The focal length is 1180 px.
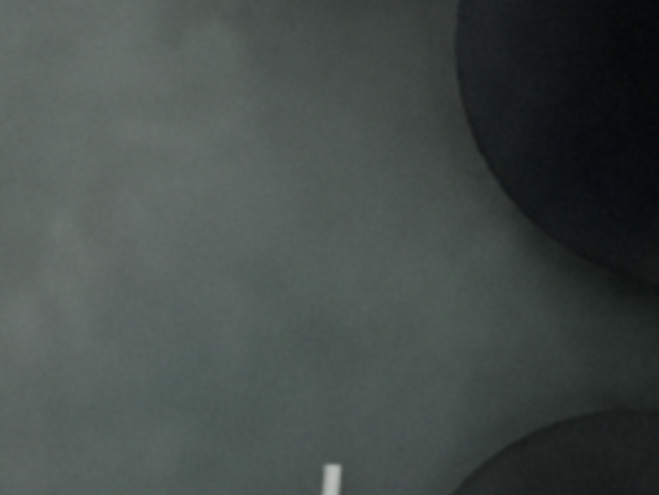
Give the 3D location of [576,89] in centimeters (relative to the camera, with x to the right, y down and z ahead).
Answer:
(2.9, -1.8, 14.1)

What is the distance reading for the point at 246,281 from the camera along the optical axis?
0.238 metres

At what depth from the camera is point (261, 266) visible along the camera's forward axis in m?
0.238

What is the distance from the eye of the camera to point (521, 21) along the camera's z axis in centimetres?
14.7

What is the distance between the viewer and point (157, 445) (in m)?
0.237

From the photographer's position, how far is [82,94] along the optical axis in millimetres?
244

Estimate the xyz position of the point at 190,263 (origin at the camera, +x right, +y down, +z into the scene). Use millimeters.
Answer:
(-28, 4, 240)

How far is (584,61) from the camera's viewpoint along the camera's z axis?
131mm

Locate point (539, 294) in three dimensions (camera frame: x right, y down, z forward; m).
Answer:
(0.042, 0.009, 0.234)

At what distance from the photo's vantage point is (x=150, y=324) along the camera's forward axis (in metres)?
0.239

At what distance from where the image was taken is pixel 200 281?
0.239 meters

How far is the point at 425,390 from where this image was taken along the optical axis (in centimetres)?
23.4

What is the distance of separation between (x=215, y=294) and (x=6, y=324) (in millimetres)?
43
